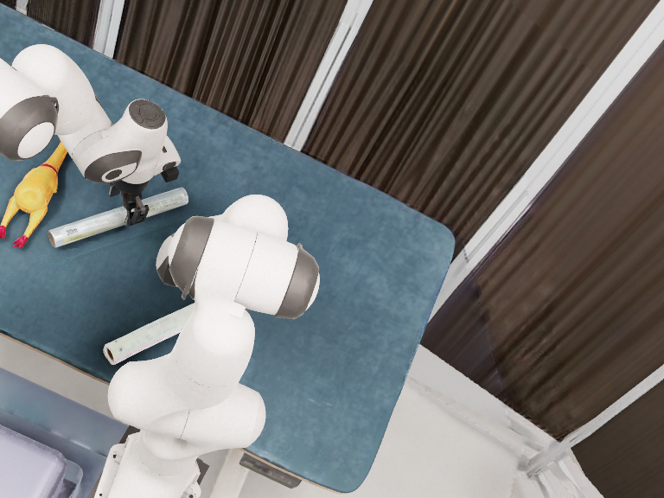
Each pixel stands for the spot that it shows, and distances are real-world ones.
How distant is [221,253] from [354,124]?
115.4 centimetres

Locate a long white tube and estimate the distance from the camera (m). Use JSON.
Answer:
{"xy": [173, 328], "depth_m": 2.217}

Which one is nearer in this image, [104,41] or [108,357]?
[108,357]

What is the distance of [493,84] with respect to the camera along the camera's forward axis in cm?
228.6

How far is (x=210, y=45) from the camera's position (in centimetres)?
256.2

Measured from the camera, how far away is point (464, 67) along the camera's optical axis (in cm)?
230.9

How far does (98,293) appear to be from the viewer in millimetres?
2246

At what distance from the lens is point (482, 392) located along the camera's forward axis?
118.71 inches

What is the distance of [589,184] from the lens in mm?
2288

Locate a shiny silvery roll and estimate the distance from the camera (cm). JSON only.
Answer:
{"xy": [111, 222], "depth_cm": 229.9}

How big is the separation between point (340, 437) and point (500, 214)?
0.627 metres

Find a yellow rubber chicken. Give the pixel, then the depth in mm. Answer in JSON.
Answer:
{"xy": [28, 192], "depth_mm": 2240}

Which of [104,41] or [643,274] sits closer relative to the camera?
[643,274]

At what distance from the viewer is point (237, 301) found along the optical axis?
62.00 inches

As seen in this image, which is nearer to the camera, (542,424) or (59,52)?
(59,52)

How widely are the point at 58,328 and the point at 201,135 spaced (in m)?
0.582

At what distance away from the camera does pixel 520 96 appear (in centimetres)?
225.7

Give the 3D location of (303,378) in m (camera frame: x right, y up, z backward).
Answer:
(-0.058, -0.265, -2.284)

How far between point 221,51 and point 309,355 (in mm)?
754

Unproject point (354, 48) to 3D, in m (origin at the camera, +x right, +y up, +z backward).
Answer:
(0.051, 0.447, -2.491)
